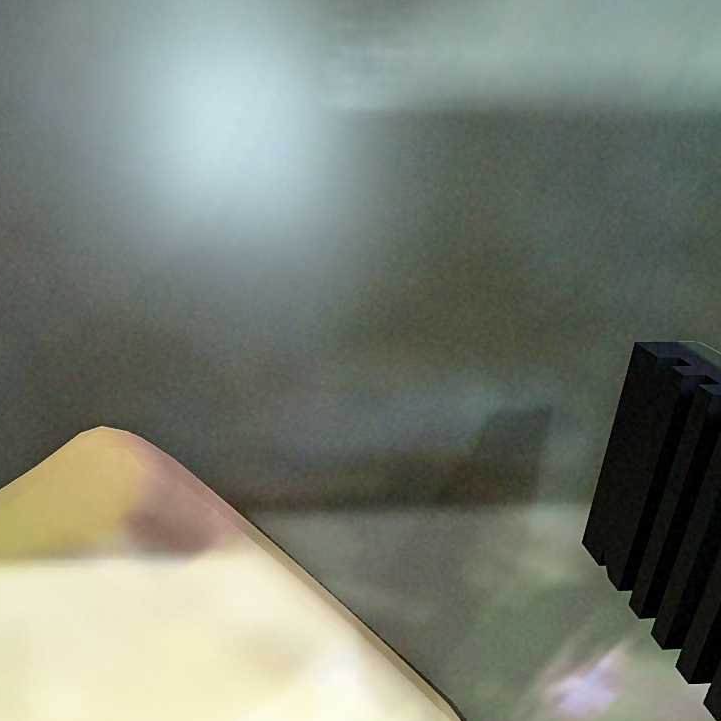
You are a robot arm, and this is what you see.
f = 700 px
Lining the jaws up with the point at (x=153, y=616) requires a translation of 0.010 m left and 0.026 m down.
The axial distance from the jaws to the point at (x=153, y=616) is 0.007 m.
